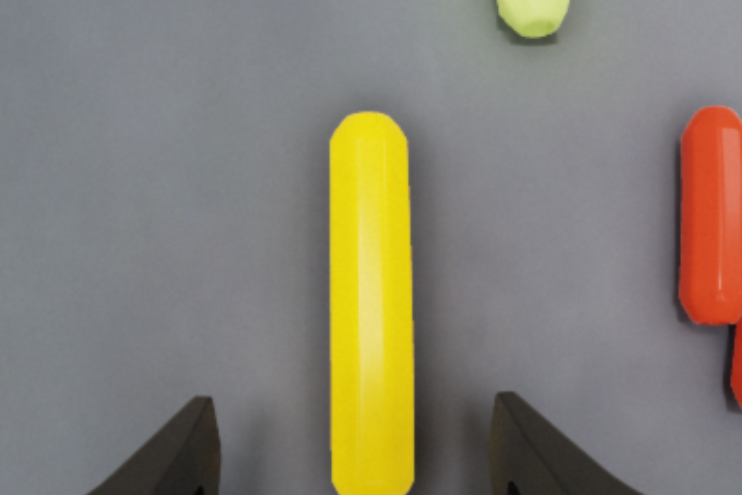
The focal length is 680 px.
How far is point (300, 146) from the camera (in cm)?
16.9
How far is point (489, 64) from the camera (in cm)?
17.5
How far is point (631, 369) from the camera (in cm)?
15.1
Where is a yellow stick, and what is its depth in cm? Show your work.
Position in the image: (378, 353)
Edge pixels: (330, 310), (412, 309)
Size in pixels = sqrt((412 - 330)**2 + (310 - 309)**2) = 82 px
Actual size ~ 1.8 cm
Distance = focal length * actual size / size in pixels = 680 * 1.8 / 82 = 14.9 cm
